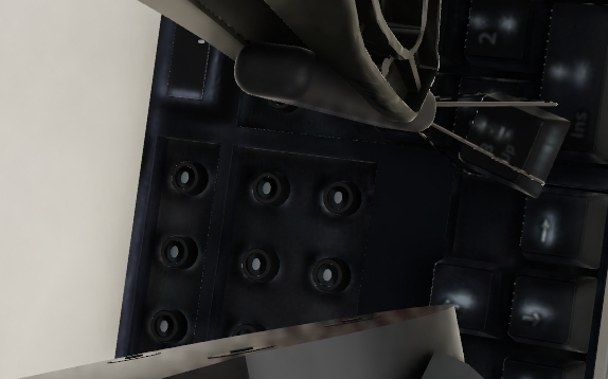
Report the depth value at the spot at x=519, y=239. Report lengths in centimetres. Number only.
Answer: 35.4
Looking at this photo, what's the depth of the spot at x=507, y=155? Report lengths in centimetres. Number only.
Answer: 30.3
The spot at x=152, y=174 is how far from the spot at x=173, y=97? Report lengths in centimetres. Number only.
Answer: 2.0
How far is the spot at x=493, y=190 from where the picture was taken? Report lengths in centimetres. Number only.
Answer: 35.7
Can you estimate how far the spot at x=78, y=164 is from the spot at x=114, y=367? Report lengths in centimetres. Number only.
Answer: 27.5
